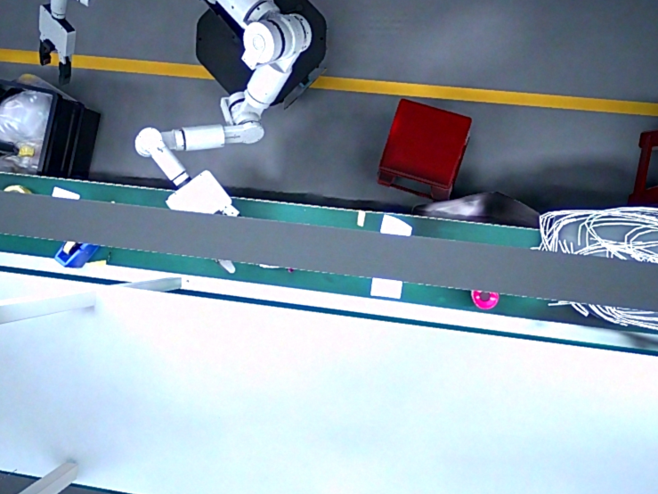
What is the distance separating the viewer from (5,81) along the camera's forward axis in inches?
95.19

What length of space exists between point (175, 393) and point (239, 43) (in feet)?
5.203

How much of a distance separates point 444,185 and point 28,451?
5.112 feet

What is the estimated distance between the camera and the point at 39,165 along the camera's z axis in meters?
2.396

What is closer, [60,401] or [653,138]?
[60,401]

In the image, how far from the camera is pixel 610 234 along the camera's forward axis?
65.66 inches

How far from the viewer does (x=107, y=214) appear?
0.882 meters

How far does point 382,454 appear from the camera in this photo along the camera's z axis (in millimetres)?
1312

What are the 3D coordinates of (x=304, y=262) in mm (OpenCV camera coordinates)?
(-36, 23, 840)

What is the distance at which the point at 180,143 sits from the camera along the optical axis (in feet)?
5.511

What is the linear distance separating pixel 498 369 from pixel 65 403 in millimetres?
1068

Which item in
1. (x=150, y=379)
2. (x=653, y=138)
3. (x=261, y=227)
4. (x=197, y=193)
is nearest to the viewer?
(x=261, y=227)

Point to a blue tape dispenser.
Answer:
(85,249)

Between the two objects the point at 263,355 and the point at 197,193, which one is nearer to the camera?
the point at 263,355

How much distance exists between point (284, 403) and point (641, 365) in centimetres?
81.6

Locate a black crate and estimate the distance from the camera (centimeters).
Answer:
[76, 123], 257.7 centimeters

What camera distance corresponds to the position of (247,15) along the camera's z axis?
1.503 metres

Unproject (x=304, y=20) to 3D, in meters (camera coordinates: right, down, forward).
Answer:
(-0.069, -0.627, 1.527)

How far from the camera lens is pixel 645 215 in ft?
5.492
